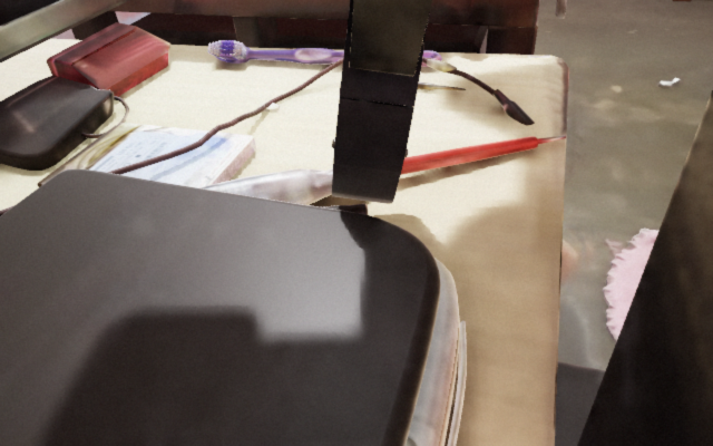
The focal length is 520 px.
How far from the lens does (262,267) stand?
0.185m

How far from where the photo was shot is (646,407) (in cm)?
23.1

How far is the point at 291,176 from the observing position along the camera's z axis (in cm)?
26.1

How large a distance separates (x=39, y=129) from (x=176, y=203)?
0.180 m

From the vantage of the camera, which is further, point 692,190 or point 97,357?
point 692,190

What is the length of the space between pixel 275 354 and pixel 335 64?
27.6 cm

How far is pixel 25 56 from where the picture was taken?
1.598 feet

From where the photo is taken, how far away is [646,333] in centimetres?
24.7

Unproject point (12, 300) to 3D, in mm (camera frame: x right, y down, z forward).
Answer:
(-120, 27, 181)

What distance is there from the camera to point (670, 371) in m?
0.208

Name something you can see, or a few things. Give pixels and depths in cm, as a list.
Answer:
- purple toothbrush (226, 49): 42.6 cm
- black pouch (29, 113): 35.1 cm
- red box (129, 64): 40.3 cm
- dark brown cable (139, 165): 27.9 cm

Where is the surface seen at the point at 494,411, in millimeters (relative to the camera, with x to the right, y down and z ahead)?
(46, 63, 174)

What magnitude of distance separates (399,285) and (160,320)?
0.079m

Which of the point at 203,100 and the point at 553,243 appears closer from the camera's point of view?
the point at 553,243

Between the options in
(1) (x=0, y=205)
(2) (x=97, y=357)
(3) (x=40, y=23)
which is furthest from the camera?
(3) (x=40, y=23)

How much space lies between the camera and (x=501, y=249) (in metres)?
0.236

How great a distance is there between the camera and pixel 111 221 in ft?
0.699

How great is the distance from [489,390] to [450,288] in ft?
0.124
